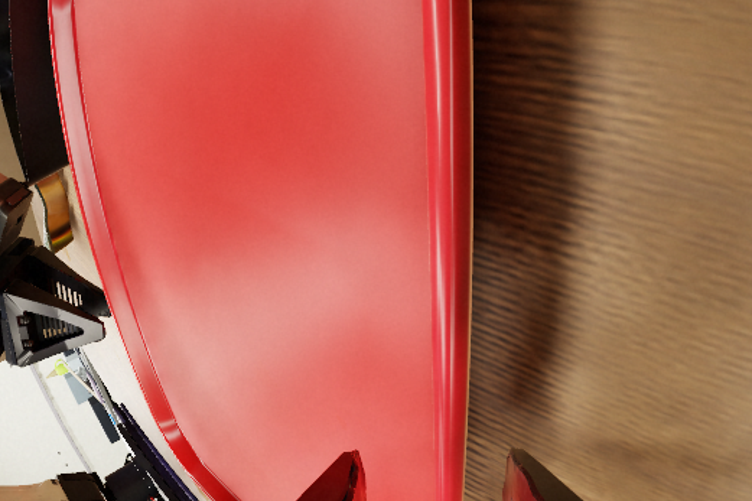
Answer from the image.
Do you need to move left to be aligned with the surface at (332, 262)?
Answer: Yep
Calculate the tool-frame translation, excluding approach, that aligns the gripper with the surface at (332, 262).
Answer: Left: 2.6 centimeters; up: 3.2 centimeters
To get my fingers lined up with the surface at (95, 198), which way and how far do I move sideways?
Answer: Left: 21.7 centimeters
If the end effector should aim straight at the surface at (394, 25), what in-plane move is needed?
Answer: Left: 0.8 centimeters; up: 8.8 centimeters
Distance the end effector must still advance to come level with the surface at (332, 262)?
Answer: About 4.1 centimeters
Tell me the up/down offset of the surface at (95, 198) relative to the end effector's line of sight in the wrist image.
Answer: Up: 2.5 centimeters
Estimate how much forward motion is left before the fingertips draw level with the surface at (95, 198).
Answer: About 18.7 centimeters
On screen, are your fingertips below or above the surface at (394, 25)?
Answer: Below
